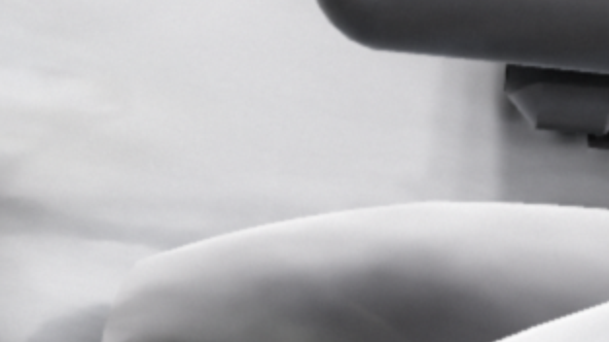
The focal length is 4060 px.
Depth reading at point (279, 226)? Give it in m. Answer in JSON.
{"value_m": 1.001}
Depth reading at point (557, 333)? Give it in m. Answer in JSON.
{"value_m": 0.731}
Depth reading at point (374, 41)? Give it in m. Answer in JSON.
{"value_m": 1.135}
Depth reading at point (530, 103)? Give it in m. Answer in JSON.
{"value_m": 1.177}
